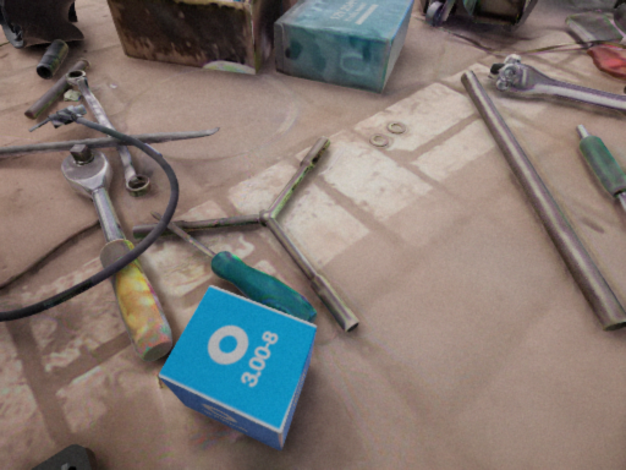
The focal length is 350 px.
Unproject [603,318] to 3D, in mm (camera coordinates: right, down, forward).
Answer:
(237, 68, 289)

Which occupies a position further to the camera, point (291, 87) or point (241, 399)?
point (291, 87)

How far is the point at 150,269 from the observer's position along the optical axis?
1.048ft

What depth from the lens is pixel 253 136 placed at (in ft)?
1.466

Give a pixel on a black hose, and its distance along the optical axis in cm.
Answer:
(60, 116), 41.8 cm

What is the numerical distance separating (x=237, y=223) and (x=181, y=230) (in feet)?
0.170

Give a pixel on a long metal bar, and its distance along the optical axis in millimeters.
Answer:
(592, 285), 303 millimeters

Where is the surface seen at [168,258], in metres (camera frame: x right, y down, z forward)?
(-0.134, 0.022, 0.327)

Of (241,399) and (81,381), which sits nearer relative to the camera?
(241,399)

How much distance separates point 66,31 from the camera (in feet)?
1.817

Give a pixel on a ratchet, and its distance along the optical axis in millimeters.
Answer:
(146, 340), 250 millimeters

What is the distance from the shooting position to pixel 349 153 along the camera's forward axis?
1.412 ft

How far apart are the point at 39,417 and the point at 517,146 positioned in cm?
51.7

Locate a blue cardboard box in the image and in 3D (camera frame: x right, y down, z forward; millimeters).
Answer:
(246, 364), at (-38, 73, 200)

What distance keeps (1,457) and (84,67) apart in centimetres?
51.3

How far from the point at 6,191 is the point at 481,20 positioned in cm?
73.1

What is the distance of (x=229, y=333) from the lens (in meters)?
0.211

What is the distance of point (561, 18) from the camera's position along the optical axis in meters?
0.717

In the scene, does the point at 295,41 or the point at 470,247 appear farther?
the point at 295,41

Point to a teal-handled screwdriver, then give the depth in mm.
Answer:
(232, 268), 294 mm

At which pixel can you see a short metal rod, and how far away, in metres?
(62, 86), 0.491 metres

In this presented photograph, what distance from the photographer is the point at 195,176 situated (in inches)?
15.65

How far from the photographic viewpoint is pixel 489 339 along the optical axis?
0.940ft
